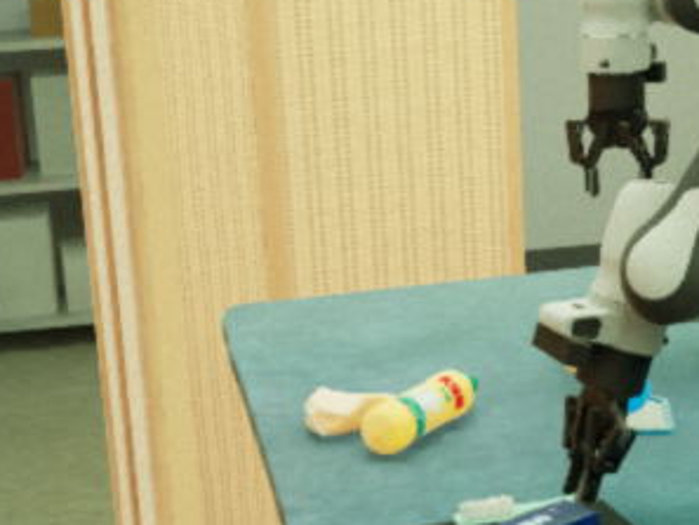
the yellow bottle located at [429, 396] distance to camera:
208 cm.
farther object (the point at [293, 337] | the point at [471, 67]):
The point at [471, 67].
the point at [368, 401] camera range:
215 cm.
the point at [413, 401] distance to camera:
205 cm.
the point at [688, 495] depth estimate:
184 cm.
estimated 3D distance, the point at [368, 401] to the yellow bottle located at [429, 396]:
11 cm.
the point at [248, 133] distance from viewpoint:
306 cm.
